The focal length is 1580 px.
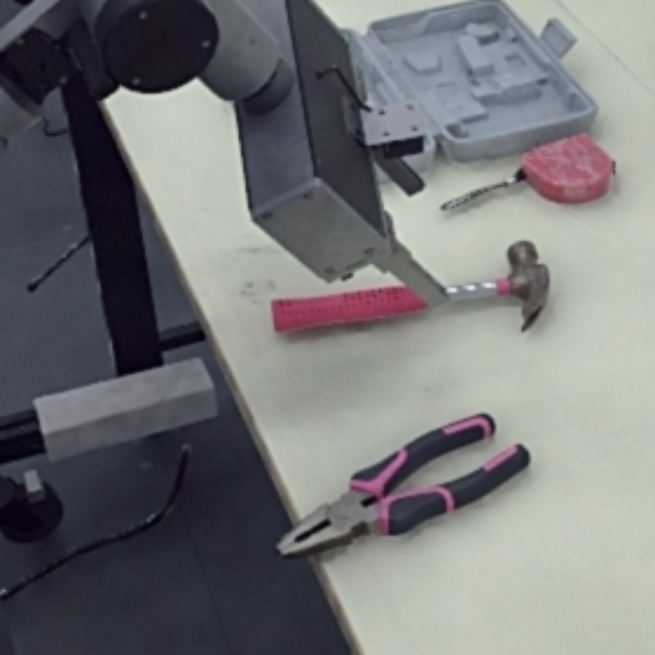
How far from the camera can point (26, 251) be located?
2330 millimetres

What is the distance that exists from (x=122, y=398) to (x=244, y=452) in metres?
0.194

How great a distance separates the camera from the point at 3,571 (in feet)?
6.033

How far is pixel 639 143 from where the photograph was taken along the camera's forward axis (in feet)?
3.800

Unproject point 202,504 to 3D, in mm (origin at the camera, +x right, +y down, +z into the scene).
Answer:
(-152, 214, 1908)

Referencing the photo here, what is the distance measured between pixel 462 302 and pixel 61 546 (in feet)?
3.189

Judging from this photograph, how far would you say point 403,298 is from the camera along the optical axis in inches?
39.62

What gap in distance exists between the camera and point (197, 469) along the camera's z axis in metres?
1.956

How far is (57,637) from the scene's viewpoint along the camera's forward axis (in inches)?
69.26

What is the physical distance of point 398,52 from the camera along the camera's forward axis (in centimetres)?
127.5

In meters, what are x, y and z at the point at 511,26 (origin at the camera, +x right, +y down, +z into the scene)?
(0.148, -0.243, 1.274)

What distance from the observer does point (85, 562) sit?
1844 mm

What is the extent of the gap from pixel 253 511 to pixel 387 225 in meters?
1.076

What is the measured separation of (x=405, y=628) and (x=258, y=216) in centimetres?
22.6

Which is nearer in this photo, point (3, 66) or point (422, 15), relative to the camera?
point (3, 66)
